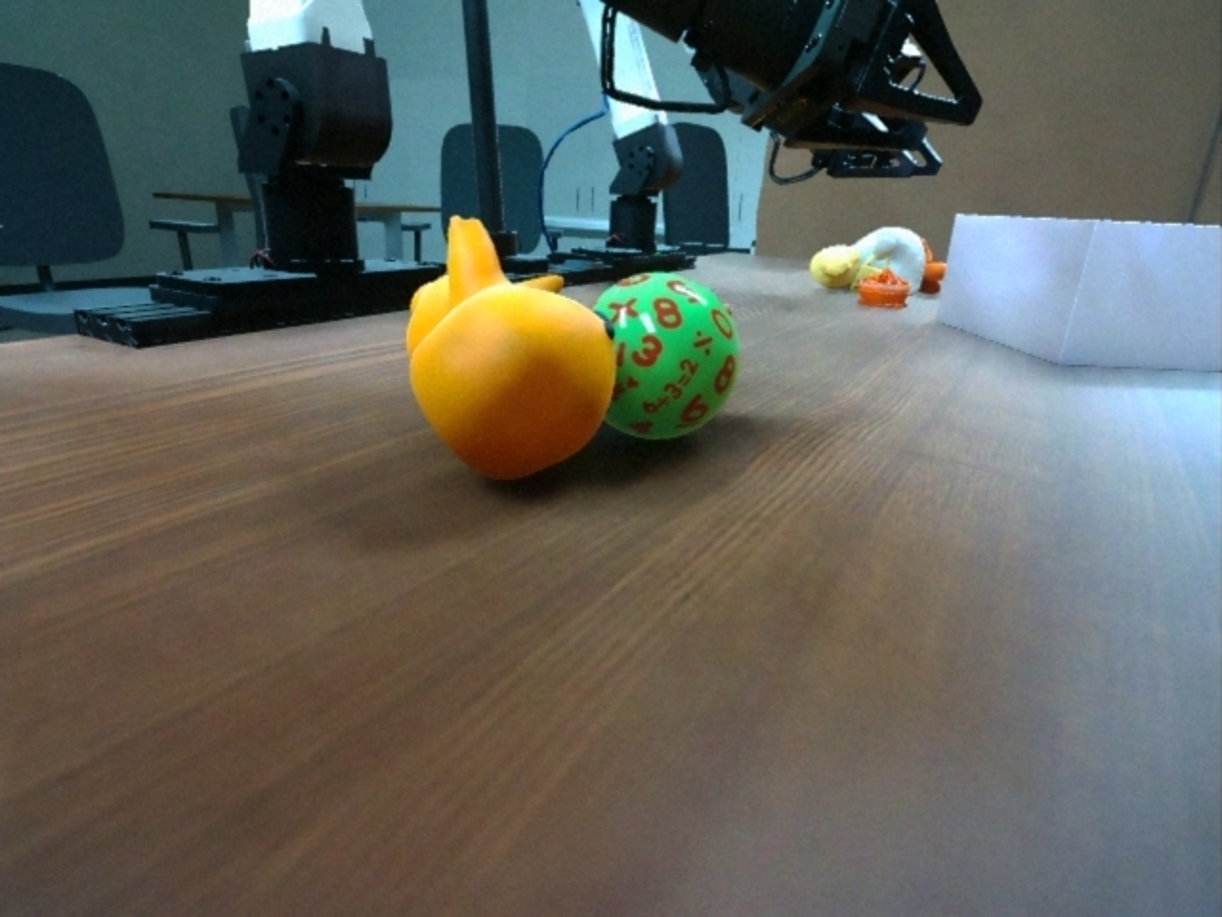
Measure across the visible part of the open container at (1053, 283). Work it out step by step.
True span ≈ 9.5 cm
Opposite edges: (1077, 366), (1084, 219)
Span in pixels = sqrt((1084 - 1077)^2 + (366 - 219)^2) = 147 px
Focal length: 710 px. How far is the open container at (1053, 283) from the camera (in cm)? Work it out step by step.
Depth = focal length * true span / span in pixels = 710 * 9.5 / 147 = 45.9 cm
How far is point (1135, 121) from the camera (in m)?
1.082
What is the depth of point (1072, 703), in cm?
14.6
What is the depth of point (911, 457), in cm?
28.9
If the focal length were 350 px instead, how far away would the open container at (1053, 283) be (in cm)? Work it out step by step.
Depth = focal length * true span / span in pixels = 350 * 9.5 / 147 = 22.6 cm
